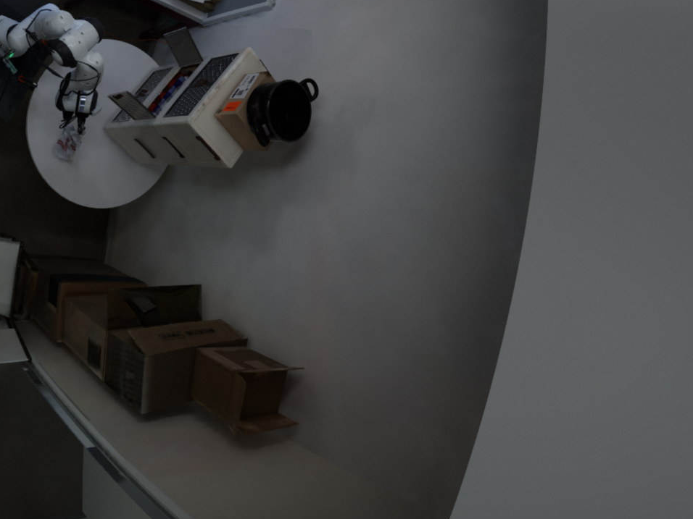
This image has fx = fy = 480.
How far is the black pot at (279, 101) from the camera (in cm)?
186.6
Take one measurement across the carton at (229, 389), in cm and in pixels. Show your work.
Physical span: about 38.3 cm
Opposite edges: (191, 386), (281, 395)
Span in pixels = sqrt((281 - 191)^2 + (395 - 386)^2) = 90 px
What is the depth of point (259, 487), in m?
1.48
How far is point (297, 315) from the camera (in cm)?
198.5
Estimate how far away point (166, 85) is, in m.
2.21
